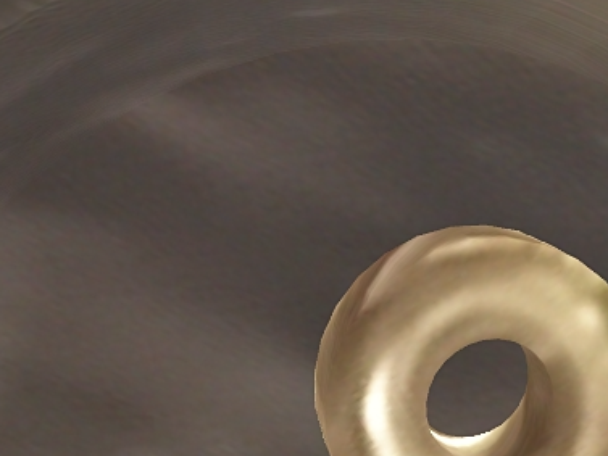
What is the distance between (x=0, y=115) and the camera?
3.62 inches

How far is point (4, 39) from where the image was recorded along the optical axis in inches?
2.90

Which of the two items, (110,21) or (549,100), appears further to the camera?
(549,100)

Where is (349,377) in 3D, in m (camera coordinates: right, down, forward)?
(0.005, 0.017, 0.122)

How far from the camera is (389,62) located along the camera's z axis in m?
0.13

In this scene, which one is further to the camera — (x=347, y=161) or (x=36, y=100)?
(x=347, y=161)

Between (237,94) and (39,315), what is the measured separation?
0.115 feet

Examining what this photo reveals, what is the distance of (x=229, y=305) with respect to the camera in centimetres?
12.9

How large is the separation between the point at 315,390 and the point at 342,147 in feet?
0.10

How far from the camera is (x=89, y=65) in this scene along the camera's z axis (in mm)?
94

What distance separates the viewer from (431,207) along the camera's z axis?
13.0 centimetres

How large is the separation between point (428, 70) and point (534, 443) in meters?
0.05

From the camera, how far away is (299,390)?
5.20 inches

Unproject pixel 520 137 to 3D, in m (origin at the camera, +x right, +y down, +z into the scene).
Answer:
(0.027, -0.011, 0.130)

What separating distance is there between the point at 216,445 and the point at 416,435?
25mm

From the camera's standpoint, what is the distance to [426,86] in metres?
0.13
